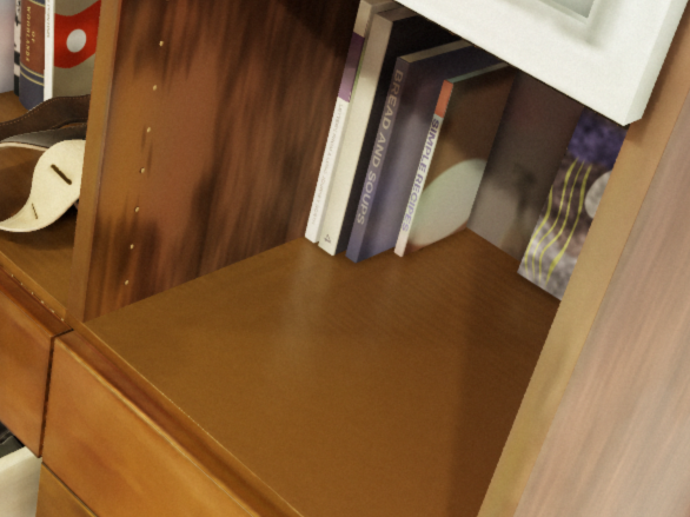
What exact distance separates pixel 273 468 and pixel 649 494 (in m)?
0.268

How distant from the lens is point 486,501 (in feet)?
2.182

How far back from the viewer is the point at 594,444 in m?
0.698

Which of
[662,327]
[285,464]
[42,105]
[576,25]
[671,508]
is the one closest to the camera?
[576,25]

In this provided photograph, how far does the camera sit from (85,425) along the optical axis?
0.893 metres

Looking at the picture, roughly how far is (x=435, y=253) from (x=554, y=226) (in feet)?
0.344

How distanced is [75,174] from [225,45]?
16.9 cm

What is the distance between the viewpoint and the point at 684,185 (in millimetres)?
578

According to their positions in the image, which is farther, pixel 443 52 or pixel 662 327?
pixel 443 52

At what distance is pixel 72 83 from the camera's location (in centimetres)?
110.2

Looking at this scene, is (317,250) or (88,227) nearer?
(88,227)

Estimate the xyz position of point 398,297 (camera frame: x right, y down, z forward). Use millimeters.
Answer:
(43, 31, 1002)

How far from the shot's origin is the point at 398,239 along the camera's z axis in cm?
104.6

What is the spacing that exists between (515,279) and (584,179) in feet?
0.364

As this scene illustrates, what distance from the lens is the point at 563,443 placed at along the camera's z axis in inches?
25.71

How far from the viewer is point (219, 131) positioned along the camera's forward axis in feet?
2.915

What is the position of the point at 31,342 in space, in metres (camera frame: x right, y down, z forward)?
(-0.232, 0.062, 0.908)
